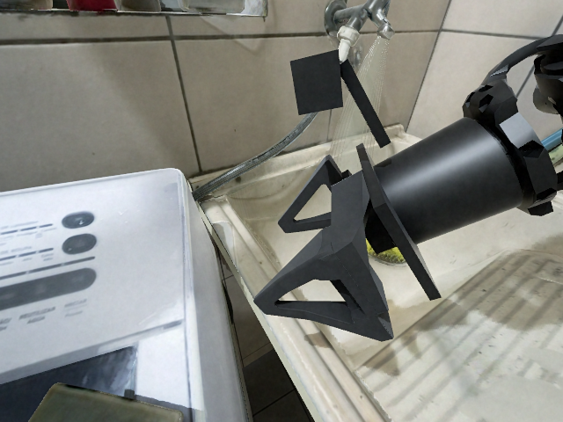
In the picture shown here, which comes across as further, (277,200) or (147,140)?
(277,200)

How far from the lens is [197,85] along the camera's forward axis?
391mm

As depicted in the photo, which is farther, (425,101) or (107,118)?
(425,101)

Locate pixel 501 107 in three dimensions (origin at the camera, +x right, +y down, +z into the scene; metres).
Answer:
(0.100, -0.047, 0.113)

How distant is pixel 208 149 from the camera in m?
0.458

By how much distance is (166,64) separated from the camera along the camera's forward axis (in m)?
0.355

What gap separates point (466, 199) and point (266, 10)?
41.6cm

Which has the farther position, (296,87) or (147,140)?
(147,140)

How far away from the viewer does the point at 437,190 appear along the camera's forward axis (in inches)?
5.04

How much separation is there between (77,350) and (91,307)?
29 millimetres

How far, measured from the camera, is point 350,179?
0.154 m

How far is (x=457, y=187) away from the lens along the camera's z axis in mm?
125

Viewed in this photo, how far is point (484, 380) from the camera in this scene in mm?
287

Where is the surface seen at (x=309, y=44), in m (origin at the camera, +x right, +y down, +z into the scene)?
(0.050, -0.301, 0.450)

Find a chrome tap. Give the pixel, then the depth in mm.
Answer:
(336,25), 448 mm

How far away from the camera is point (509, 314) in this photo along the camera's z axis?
14.42 inches

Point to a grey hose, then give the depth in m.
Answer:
(230, 176), 0.419 m

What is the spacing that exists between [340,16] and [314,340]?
1.645 feet

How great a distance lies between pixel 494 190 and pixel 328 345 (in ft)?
0.701
